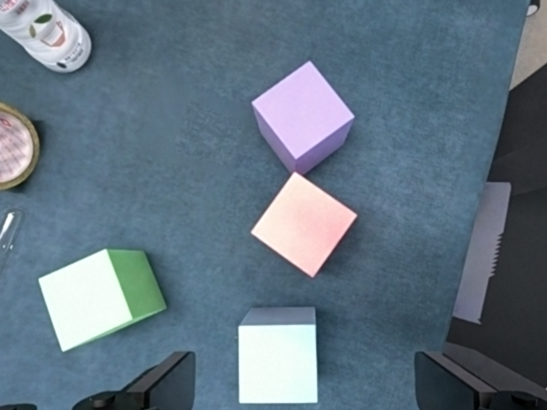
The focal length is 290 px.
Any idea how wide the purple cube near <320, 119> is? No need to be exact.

9cm

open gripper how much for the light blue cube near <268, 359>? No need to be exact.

7cm

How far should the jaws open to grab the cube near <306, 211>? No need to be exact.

7cm

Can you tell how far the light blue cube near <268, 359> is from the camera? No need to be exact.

26cm

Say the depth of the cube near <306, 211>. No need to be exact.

27cm

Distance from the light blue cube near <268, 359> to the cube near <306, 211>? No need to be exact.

14cm

